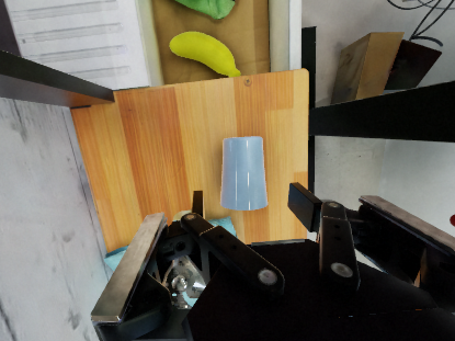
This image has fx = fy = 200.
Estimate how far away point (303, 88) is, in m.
0.209
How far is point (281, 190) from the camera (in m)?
0.236
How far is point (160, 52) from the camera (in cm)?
29.1
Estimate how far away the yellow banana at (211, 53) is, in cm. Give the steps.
Physical span ≈ 8.0 cm
Endpoints: (174, 37), (234, 63)
Apparent span = √((234 − 174)² + (63 − 37)²) = 65 px
Distance = focal length × physical span / apparent span = 200 × 8.0 / 65 = 24.6 cm
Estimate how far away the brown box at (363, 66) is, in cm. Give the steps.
Physical span ≈ 16.5 cm
Endpoints: (340, 58), (389, 76)
Apparent span = √((389 − 340)² + (76 − 58)²) = 52 px
Distance = focal length × physical span / apparent span = 200 × 16.5 / 52 = 63.5 cm
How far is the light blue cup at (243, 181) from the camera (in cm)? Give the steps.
Physical span ≈ 6.7 cm
Endpoints: (243, 137), (243, 210)
Apparent span = 210 − 137 = 73 px
Distance = focal length × physical span / apparent span = 200 × 6.7 / 73 = 18.4 cm
